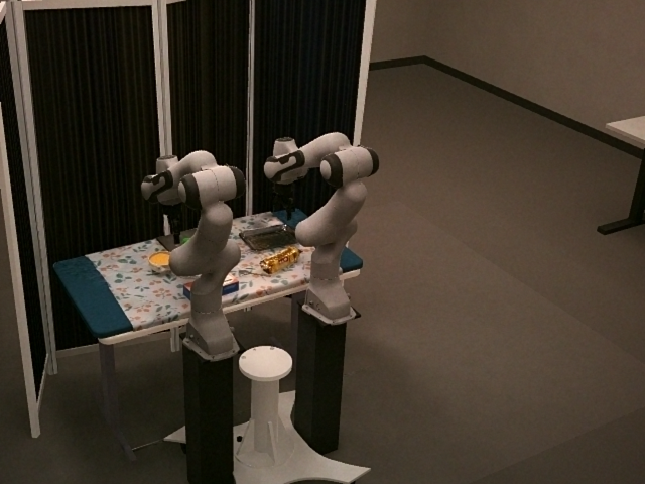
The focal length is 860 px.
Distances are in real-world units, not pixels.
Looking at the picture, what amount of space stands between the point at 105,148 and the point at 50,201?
0.328m

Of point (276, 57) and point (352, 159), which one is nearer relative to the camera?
point (352, 159)

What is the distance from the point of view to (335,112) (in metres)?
4.034

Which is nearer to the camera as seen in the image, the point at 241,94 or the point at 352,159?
the point at 352,159

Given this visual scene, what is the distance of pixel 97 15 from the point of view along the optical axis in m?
3.441

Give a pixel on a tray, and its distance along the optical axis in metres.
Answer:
(268, 238), 3.876 metres

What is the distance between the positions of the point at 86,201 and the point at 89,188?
0.064 metres

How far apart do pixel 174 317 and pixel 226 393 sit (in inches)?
13.91

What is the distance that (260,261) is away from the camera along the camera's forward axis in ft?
11.778

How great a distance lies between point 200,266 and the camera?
2932 mm

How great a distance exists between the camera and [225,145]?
13.441 feet

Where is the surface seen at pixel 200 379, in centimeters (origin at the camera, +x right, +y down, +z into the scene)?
(-44.7, 50.2, 314.1)

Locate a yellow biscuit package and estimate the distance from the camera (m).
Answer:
(288, 256), 3.635 m

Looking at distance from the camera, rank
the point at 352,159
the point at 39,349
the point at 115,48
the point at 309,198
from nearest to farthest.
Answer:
the point at 352,159
the point at 115,48
the point at 39,349
the point at 309,198

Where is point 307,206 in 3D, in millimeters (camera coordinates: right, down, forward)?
(-73, -178, 4292)

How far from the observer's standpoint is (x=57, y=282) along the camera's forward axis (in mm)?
3902

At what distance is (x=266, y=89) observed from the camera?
4093 mm

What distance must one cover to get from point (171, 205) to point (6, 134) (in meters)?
0.663

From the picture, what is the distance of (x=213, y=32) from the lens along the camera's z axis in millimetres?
3789
